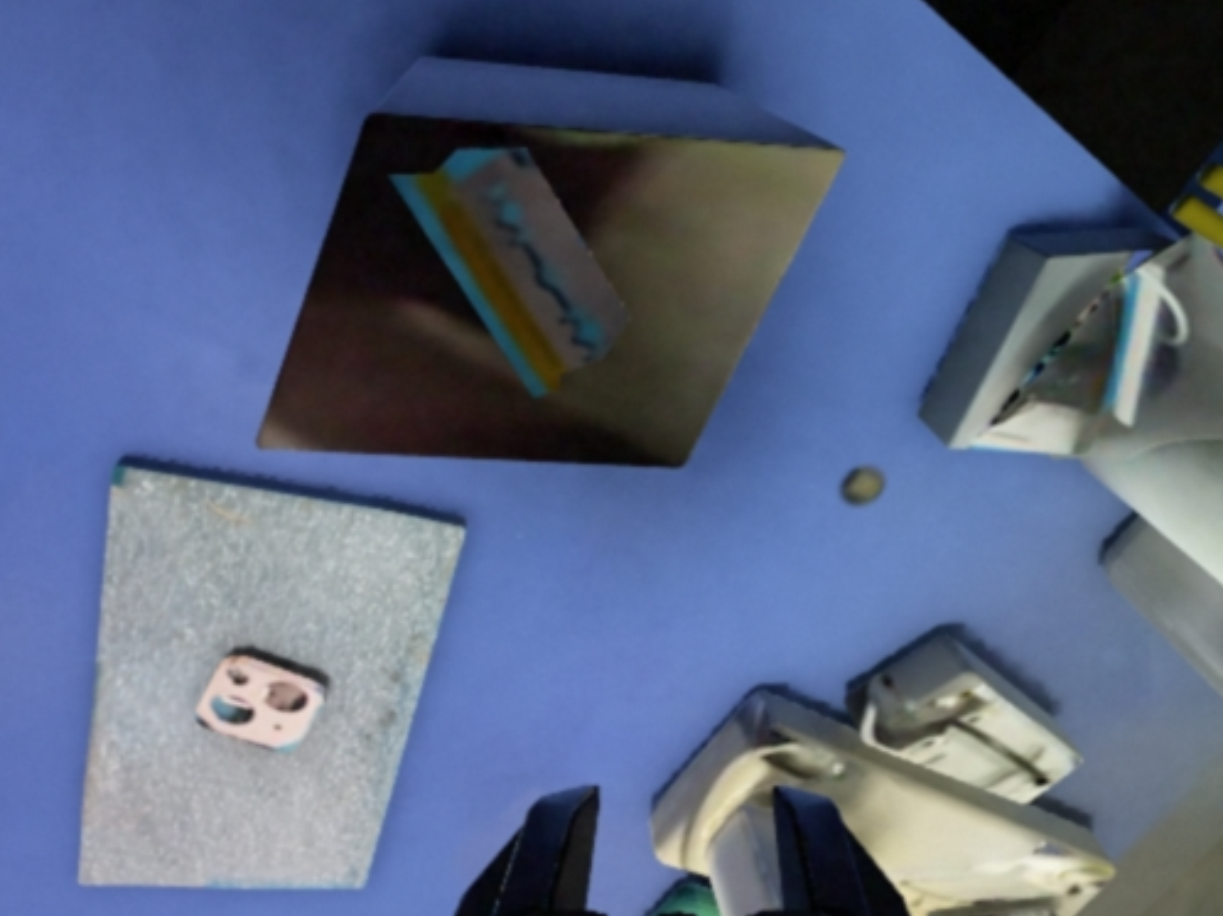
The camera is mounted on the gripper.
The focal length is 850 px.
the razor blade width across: 0.022 m
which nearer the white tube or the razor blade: the razor blade
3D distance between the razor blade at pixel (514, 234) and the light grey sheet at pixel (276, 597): 0.197 m
